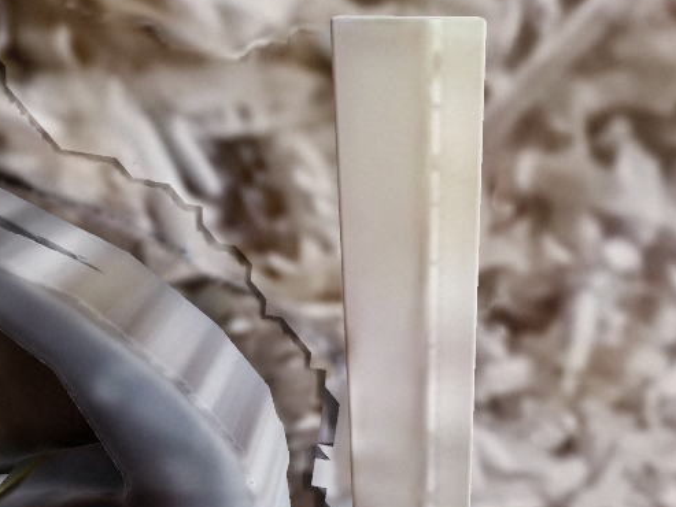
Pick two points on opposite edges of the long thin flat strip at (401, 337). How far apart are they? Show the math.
Actual span ~ 1.4 cm
Edge pixels: (344, 337), (475, 337)
Apparent span = 475 - 344 = 131 px
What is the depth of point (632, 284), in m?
0.144
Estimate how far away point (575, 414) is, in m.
0.153
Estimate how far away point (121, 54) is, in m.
0.132
